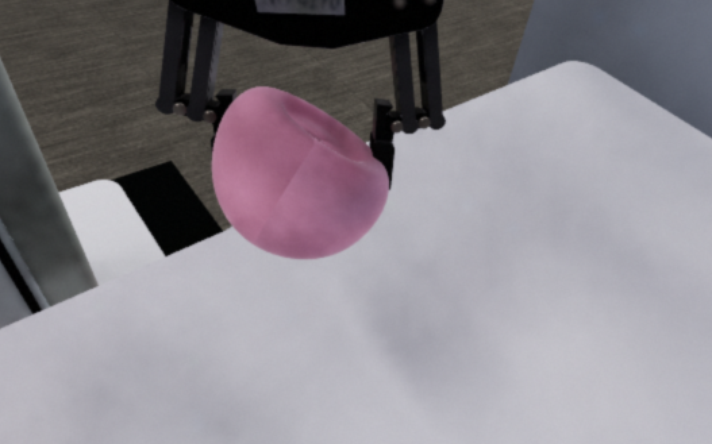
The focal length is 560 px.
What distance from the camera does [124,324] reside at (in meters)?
0.322

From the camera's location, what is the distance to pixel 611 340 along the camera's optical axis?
33.6 cm

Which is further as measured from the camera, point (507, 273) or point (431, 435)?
point (507, 273)

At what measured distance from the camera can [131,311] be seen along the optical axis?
329 millimetres

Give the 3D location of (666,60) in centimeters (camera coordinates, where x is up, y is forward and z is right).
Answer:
(17.0, 56.5, 32.5)

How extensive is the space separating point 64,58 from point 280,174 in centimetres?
187.5

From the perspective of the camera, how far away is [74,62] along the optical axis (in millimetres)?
1775

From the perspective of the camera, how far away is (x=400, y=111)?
0.210 metres

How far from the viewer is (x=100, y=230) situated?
940mm

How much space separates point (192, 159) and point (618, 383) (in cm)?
136.2

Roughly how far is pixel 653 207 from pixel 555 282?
0.129m

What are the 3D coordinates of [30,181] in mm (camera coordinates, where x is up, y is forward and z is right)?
(40, 601, -327)

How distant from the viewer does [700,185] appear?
0.448 metres

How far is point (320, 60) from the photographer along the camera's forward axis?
191.0cm

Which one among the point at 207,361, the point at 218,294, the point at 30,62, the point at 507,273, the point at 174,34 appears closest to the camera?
the point at 174,34

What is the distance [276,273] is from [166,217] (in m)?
1.093

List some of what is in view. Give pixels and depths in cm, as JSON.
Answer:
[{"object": "pink peach", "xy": [270, 150], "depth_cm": 17.8}]

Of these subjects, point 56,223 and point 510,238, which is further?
point 56,223
